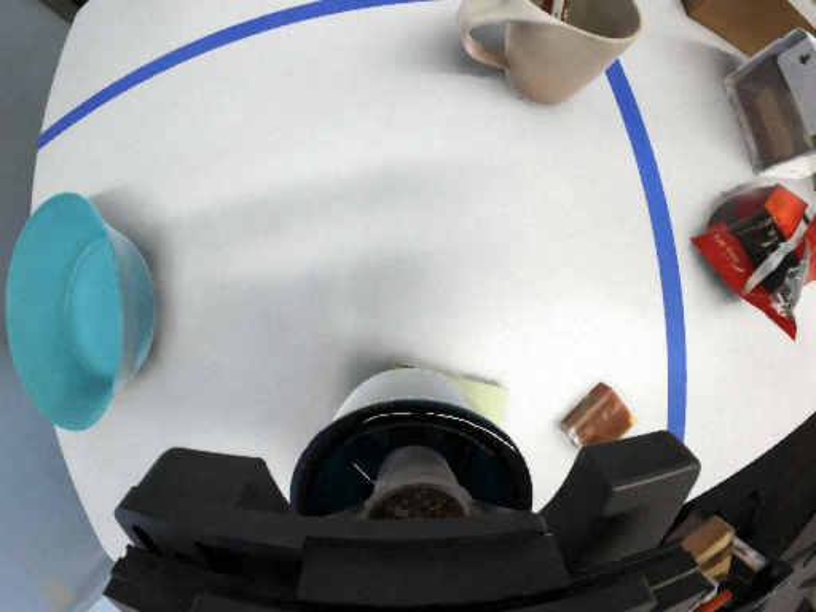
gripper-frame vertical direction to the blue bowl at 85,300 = Up
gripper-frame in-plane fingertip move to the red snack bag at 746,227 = Right: 27 centimeters; up: 13 centimeters
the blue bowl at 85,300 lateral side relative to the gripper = Left
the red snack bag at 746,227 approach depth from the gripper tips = 9 centimeters
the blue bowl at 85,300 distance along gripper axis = 11 centimeters
